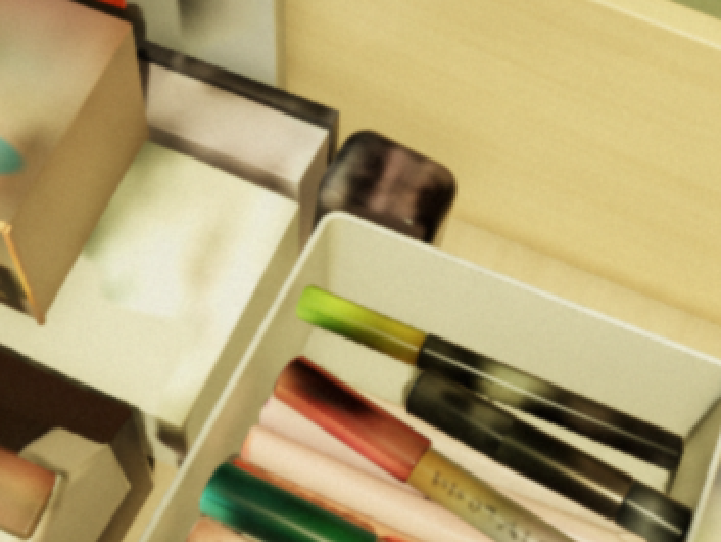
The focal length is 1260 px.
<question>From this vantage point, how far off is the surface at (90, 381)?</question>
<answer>Estimated at 40.8 centimetres.</answer>
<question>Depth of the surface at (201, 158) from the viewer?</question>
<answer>It's 45.4 centimetres away.</answer>
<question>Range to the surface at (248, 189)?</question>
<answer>Close to 44.6 centimetres.</answer>
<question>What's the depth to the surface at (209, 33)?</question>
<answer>Roughly 45.5 centimetres from the viewpoint.</answer>
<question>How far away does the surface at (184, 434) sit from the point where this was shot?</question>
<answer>Depth: 40.8 centimetres.</answer>
